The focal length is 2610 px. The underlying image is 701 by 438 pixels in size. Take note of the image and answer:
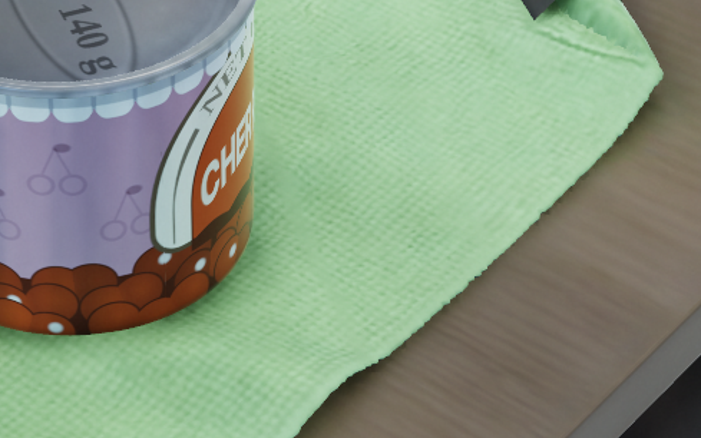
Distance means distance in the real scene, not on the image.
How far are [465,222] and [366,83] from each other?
0.142ft

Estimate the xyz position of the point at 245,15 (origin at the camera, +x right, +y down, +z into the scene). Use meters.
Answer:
(-0.017, -0.034, 0.428)

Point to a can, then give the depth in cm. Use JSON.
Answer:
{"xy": [102, 225], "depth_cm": 43.3}

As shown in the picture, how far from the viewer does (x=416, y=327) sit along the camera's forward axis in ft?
1.495

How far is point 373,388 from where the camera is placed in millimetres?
447

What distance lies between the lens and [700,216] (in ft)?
1.580

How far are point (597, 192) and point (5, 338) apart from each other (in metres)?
0.114

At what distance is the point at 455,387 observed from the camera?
1.468 feet

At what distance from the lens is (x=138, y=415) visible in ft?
1.439

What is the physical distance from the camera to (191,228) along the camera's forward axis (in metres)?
0.444

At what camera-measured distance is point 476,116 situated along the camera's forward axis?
1.639ft

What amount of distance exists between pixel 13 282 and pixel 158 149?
3.7cm

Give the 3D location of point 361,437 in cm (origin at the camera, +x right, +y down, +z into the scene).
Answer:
(0.2, 3.6, 43.8)

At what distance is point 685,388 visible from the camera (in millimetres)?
506

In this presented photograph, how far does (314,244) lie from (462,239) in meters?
0.027
